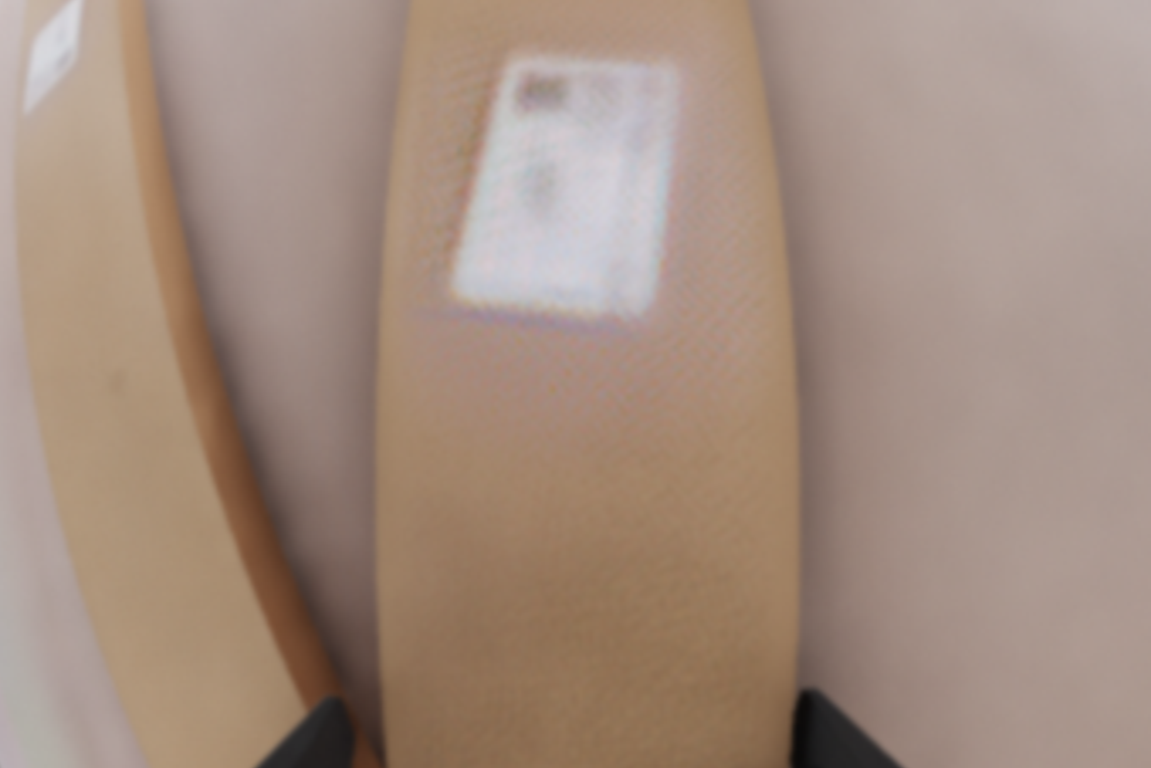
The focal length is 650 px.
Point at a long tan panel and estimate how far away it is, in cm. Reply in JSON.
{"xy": [553, 356], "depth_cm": 11.9}
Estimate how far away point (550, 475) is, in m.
0.119
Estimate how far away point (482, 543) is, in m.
0.121
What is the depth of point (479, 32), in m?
0.125
